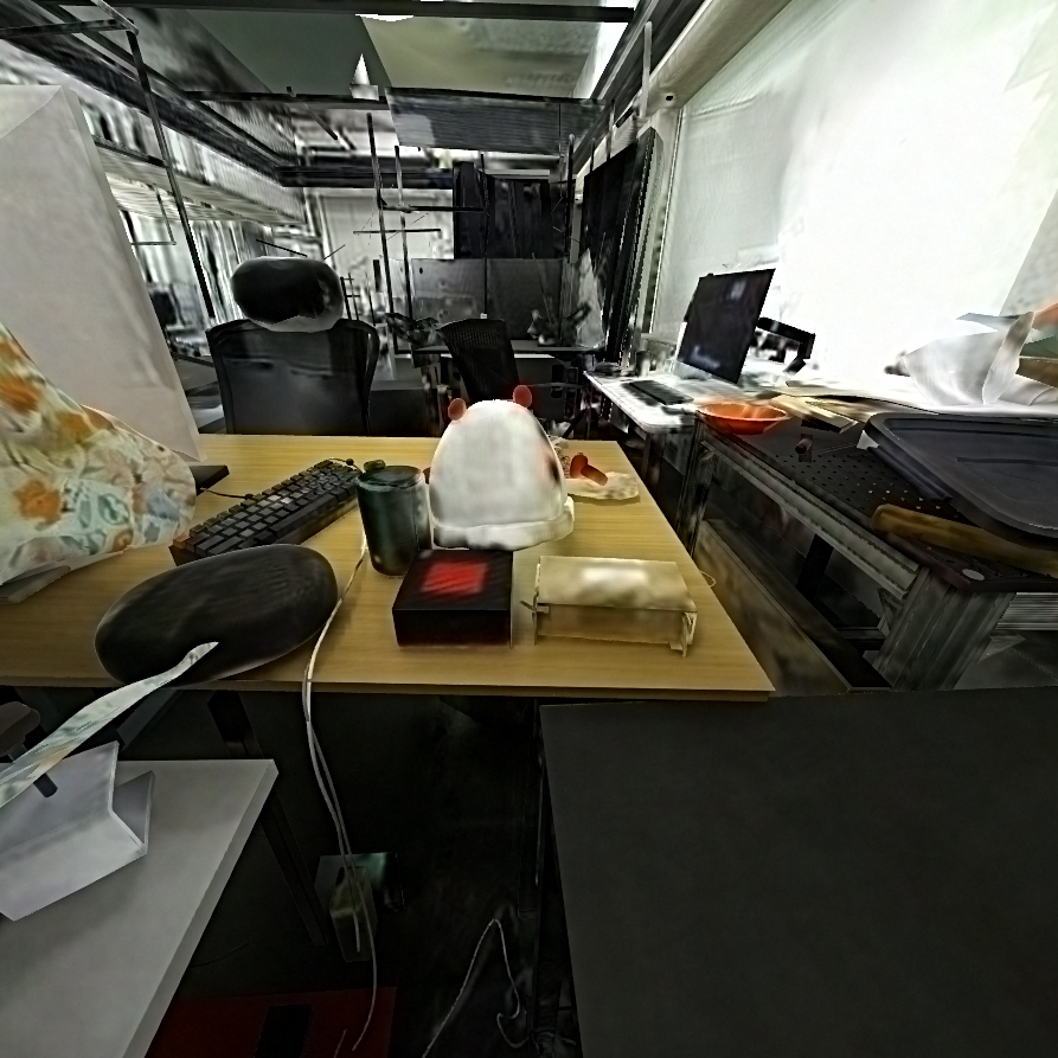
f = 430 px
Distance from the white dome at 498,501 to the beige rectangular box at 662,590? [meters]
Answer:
Approximately 0.208 m.
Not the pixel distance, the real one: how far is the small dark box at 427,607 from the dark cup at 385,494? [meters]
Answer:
About 0.148 m, straight-line.
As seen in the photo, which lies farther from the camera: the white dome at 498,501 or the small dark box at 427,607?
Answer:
That's the white dome.
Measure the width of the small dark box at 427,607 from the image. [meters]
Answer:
Around 0.119 m, I'd say.
